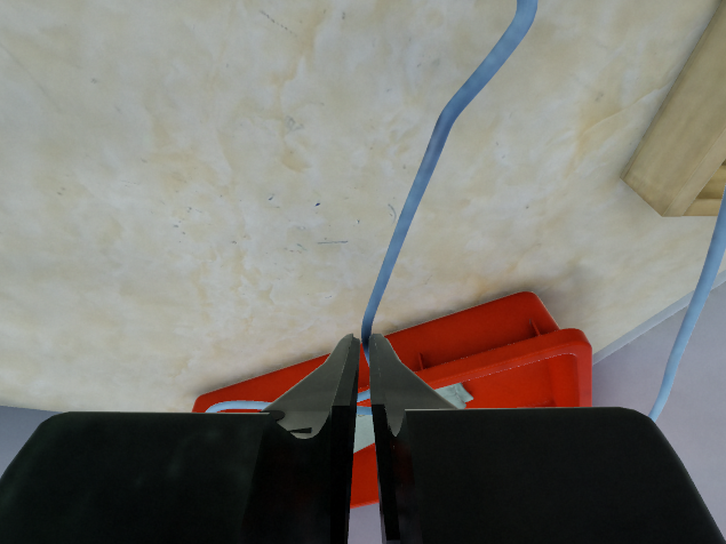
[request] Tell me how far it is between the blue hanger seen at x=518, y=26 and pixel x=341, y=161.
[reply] They're about 20.3 centimetres apart.
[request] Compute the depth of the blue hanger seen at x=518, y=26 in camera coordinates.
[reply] Looks like 7.3 centimetres.
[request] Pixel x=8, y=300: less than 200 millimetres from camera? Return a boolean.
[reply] False
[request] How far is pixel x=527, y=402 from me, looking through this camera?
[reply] About 55.0 centimetres.
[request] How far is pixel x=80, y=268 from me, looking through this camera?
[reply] Maybe 31.5 centimetres.
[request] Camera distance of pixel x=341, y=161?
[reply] The camera is 26.8 centimetres from pixel x=341, y=161.
